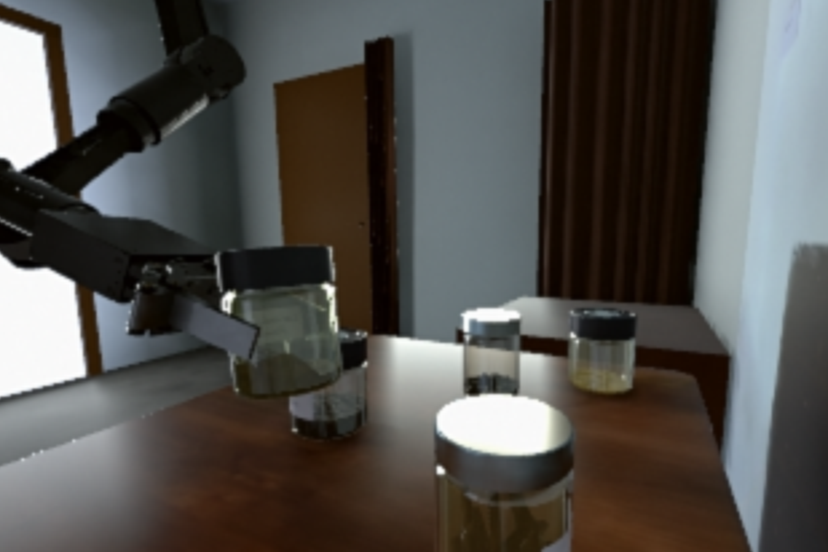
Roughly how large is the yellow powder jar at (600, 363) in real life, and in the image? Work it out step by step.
True span ≈ 7.3 cm
Edge pixels: (599, 393), (602, 340)
Span in the image = √((602 - 599)² + (393 - 340)²) = 53 px
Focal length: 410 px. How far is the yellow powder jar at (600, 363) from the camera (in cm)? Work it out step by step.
Distance = focal length · true span / span in the image = 410 · 7.3 / 53 = 56.5 cm
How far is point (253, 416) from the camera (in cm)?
50.0
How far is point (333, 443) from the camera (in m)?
0.43
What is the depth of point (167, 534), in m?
0.30
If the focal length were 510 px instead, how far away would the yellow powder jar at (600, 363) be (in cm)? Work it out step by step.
Distance = focal length · true span / span in the image = 510 · 7.3 / 53 = 70.2 cm
